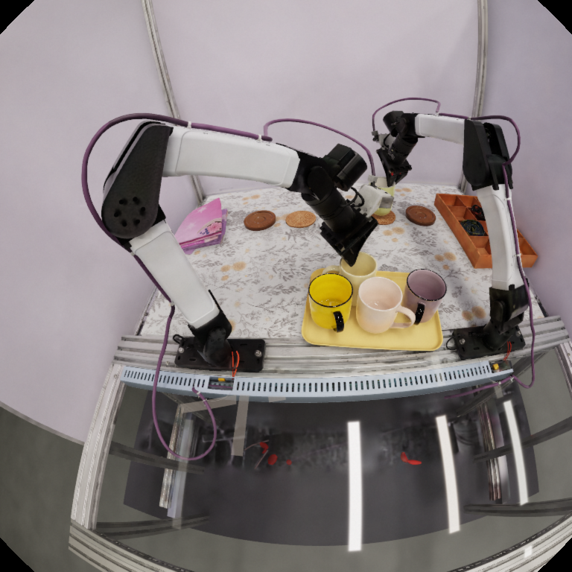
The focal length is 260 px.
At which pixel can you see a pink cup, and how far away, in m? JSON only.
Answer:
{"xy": [369, 308], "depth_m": 0.468}

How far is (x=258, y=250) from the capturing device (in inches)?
30.19

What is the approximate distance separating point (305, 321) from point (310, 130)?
2.427 feet

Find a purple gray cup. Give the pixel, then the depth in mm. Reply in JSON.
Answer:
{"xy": [419, 289], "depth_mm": 555}

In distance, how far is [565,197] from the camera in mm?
389

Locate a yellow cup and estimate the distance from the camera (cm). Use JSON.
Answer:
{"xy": [339, 291], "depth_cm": 56.8}

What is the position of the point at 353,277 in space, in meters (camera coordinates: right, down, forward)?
(0.136, -0.017, 0.518)

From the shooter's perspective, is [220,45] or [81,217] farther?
[220,45]

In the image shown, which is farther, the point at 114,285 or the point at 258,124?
the point at 258,124

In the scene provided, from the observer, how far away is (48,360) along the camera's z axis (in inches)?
14.17

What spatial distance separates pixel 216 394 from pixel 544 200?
1029 millimetres

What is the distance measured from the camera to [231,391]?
0.482m

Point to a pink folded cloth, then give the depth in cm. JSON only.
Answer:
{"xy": [194, 235], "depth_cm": 79.5}

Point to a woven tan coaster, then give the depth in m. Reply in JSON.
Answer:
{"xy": [293, 219], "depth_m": 0.847}

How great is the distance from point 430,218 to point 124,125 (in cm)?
101.3

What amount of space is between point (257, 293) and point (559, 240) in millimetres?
883

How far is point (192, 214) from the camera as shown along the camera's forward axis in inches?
35.55

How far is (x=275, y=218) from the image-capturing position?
0.853 m

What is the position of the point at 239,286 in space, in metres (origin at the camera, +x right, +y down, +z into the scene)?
(-0.121, 0.001, 0.677)

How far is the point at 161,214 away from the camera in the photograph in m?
0.266

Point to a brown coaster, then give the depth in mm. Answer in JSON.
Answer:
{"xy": [420, 219], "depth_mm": 774}

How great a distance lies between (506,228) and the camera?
34.8cm

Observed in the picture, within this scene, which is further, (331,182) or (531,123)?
(531,123)
